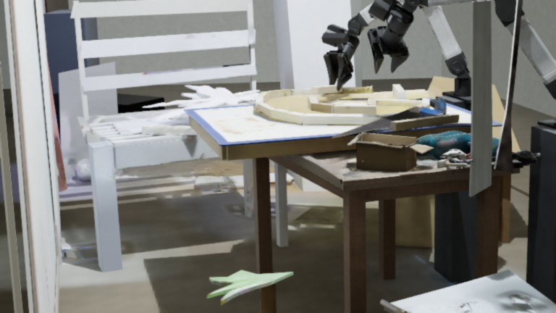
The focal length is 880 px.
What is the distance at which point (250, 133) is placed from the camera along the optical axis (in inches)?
98.69

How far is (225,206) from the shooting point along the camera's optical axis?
390.8 cm

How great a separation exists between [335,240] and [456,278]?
1.888ft

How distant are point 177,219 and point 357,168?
61.29 inches

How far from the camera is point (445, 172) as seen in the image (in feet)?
7.323

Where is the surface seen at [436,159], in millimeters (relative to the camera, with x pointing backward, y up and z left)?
(-2407, -9, -431)

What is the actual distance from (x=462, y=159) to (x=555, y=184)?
0.322m

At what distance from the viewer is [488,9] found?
7.065ft

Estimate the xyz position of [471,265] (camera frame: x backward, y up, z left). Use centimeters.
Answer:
(-310.0, -38.2, -67.9)

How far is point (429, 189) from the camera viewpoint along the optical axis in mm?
2317

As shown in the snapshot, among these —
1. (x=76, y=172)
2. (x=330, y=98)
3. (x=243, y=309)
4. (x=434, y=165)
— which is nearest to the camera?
(x=434, y=165)

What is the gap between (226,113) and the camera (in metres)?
2.855

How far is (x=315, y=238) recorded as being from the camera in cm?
350.9

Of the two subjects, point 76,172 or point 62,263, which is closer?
point 62,263

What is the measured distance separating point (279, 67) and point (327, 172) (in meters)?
2.142

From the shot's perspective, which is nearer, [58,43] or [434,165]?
[434,165]

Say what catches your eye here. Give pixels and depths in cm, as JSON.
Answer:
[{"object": "long wooden plank", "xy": [422, 120], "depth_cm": 251.3}, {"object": "hand saw", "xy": [437, 109], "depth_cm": 262.8}]

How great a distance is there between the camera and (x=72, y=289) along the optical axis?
2956 millimetres
